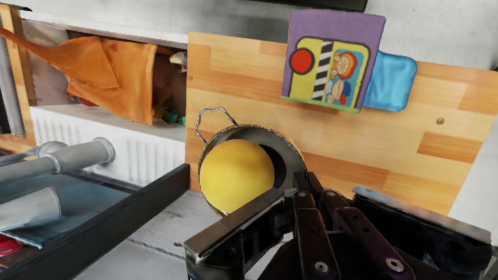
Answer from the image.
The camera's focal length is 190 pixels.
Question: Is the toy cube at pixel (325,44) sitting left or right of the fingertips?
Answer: Pretty sure it's right.

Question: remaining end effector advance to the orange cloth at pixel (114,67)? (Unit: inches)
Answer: Something like 8.8 in.

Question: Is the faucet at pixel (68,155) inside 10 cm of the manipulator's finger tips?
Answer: no

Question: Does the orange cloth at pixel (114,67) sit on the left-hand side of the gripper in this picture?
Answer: yes

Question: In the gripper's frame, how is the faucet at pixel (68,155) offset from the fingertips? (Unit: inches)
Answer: Go 13.0 in to the left, 0.7 in down and 5.6 in forward.

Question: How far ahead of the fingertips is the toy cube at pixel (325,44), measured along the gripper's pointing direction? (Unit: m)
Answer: Close to 0.030 m.

